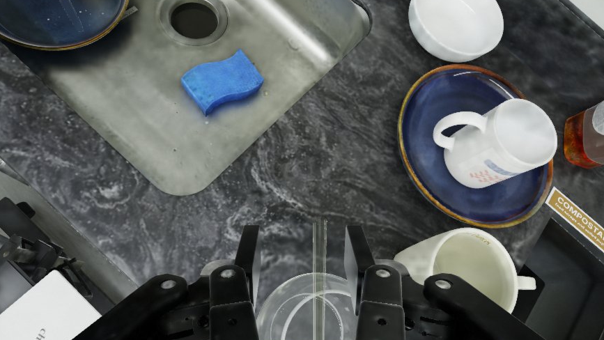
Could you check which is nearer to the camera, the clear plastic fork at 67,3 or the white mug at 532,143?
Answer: white mug
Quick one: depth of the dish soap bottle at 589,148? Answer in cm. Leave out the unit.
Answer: 51.9
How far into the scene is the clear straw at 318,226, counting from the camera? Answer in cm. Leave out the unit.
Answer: 26.7
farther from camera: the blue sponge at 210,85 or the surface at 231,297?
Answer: blue sponge at 210,85
